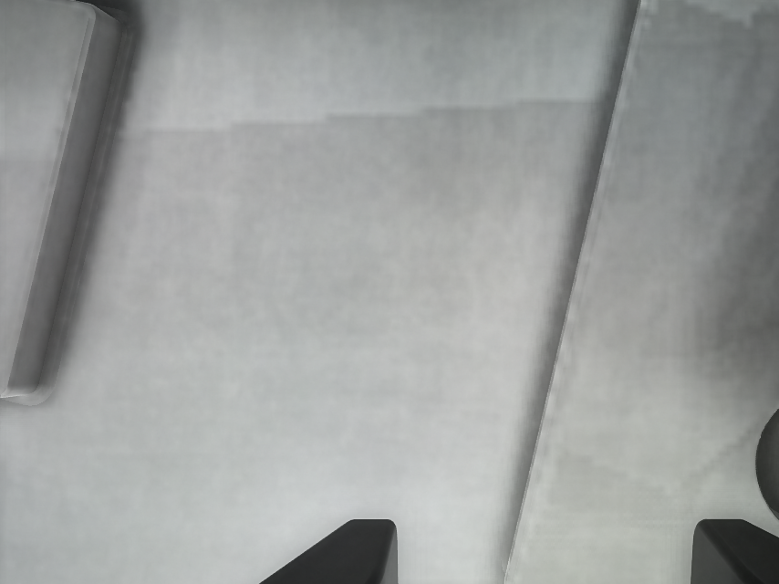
Input: In the wrist cam view, is the spot at column 659, row 438 up or down from where the gripper points, and by how much?
Output: up by 5 mm
Input: In the wrist cam view, is the spot at column 213, row 319 up or down from where the gripper points, and by how much?
Output: up by 12 mm
Input: With 80 mm more along my pointing direction, would I still be short of the spot at column 213, row 319?
(A) Yes
(B) No
Output: B
Input: how far is the spot at column 472, row 505 in front of gripper along the direction its pointing
(A) 33 mm
(B) 17 mm
(C) 118 mm
(D) 62 mm
Output: A
Input: How far left or right should I steer the arm to line up with the spot at column 472, row 505?
Output: left by 6 mm
Input: Need depth of the spot at column 659, row 438 from the camera.
(A) 53 mm
(B) 26 mm
(C) 110 mm
Output: C
Input: Tell me which way, left or right, the TCP should go for the spot at column 659, row 438.
(A) right
(B) left
Output: A
Input: From the jaws, how far left or right is the spot at column 213, row 319?
(A) right by 39 mm
(B) left by 39 mm
Output: B
